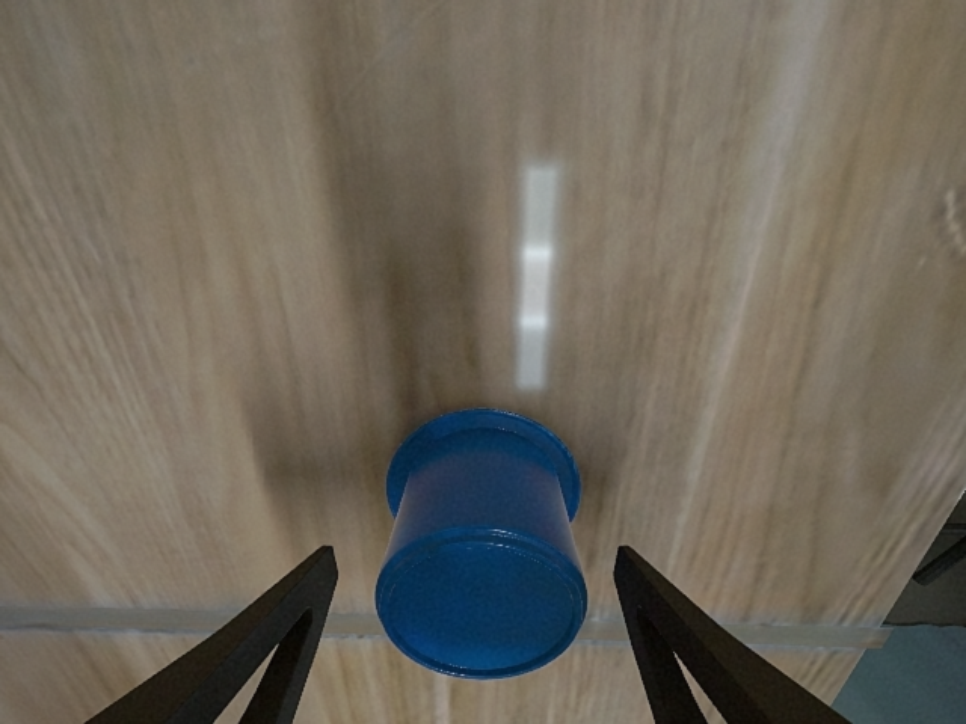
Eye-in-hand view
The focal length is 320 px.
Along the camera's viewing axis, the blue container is 8.6 cm out.
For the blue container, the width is 5.2 cm.
